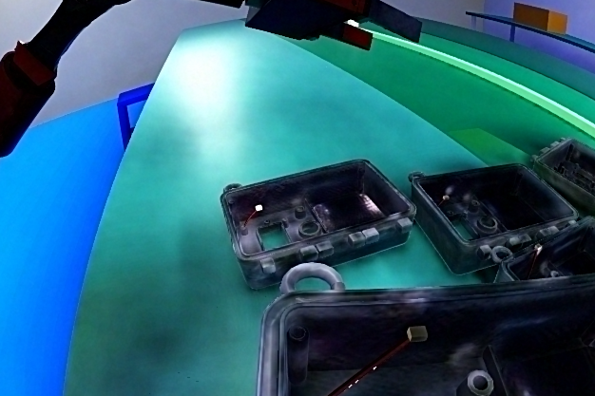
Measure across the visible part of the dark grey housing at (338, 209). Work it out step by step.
Actual span ≈ 13.8 cm
Edge pixels: (231, 240), (401, 191)
Apparent span = sqrt((401 - 231)^2 + (240 - 191)^2) = 177 px
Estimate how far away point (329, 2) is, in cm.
24.2
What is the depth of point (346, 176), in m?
0.311
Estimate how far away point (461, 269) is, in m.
0.228
